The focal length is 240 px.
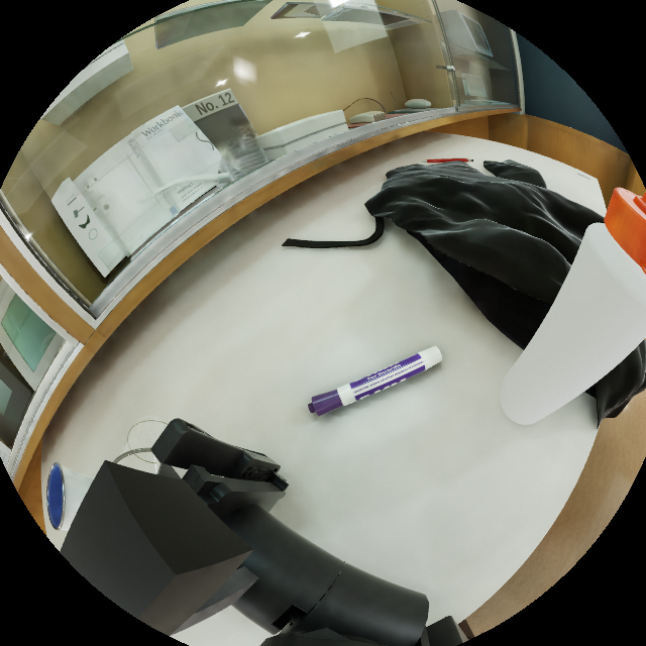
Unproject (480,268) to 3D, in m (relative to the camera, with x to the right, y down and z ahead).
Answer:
(0.129, -0.044, 0.163)

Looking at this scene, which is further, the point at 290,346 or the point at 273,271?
the point at 273,271

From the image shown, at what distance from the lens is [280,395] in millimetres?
223

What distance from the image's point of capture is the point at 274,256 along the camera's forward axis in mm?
375

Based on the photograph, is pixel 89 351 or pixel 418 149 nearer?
pixel 89 351

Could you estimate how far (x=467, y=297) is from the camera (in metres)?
0.23

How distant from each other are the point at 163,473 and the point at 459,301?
321 millimetres

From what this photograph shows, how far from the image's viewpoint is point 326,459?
0.17 m

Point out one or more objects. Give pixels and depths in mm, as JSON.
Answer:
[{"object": "marker", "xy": [389, 379], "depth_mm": 187}, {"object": "black cloth", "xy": [490, 249], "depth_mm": 164}, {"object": "squeeze bottle", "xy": [569, 342], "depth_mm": 70}]

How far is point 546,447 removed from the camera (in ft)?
0.38

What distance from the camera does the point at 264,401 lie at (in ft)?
0.73

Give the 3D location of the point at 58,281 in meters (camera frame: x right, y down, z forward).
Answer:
(-0.378, -0.060, 0.188)

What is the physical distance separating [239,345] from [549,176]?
812 mm

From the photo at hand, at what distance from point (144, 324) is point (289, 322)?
0.34 metres

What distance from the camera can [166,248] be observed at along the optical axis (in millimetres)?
285

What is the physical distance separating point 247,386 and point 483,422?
22.7 centimetres

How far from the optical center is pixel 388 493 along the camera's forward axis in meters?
0.14

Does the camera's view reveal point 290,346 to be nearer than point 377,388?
No
